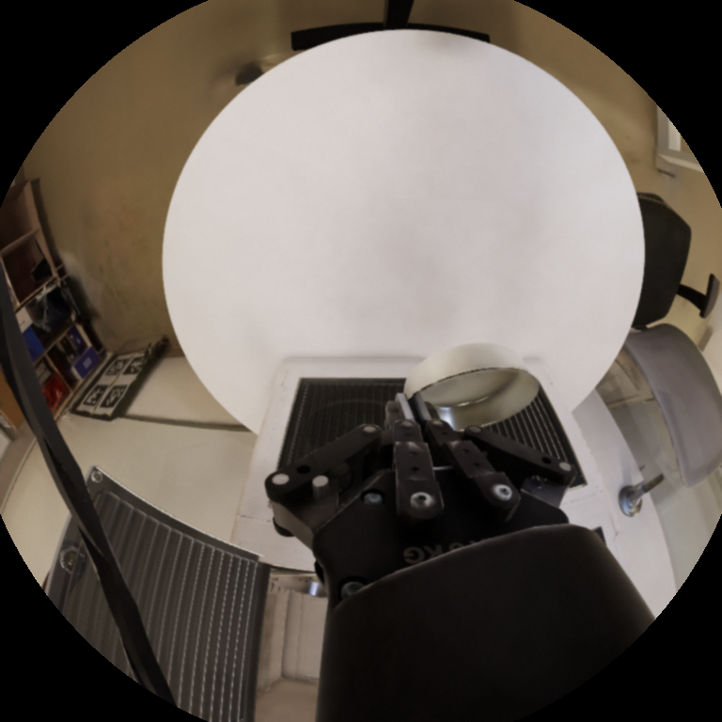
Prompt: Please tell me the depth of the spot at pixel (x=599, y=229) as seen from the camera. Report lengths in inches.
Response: 10.3in.

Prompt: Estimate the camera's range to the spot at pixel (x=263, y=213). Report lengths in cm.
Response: 29.3cm.

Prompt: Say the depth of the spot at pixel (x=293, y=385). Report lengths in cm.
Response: 39.3cm.

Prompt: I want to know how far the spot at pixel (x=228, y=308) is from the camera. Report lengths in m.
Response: 0.385m.

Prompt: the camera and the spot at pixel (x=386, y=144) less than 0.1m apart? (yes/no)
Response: No.

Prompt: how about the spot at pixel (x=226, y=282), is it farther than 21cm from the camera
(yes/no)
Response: Yes.

